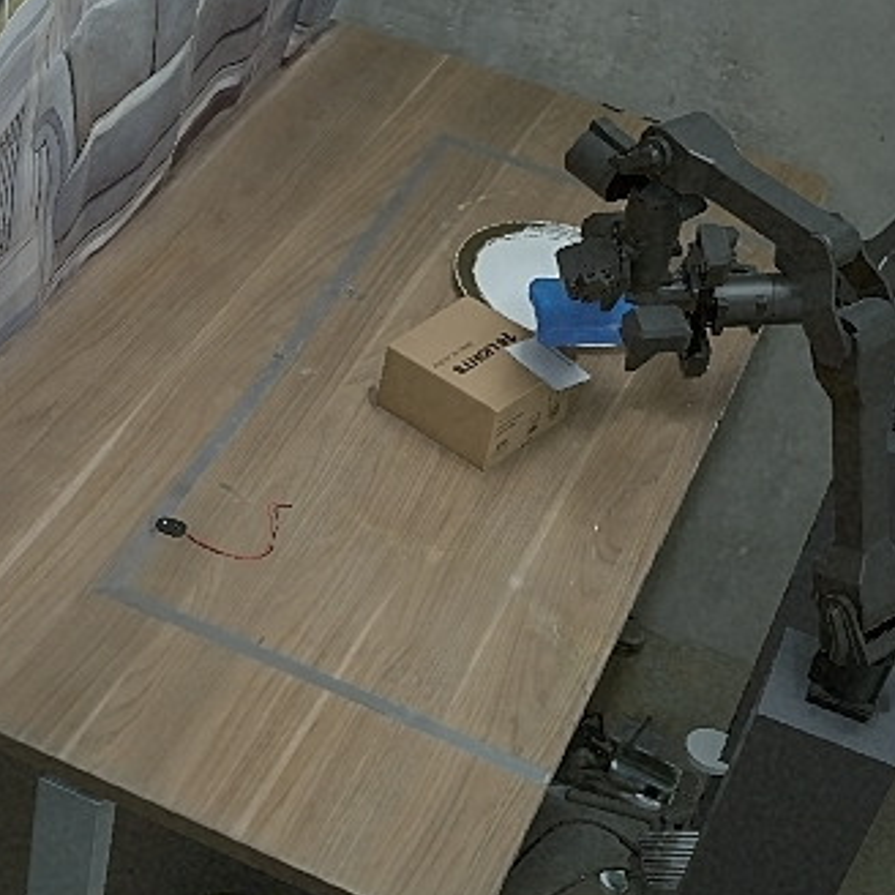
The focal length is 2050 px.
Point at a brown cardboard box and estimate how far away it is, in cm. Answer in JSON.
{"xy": [435, 364], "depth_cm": 220.8}
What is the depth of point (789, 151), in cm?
280.8
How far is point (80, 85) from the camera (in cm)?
221.1
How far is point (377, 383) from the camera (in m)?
2.319
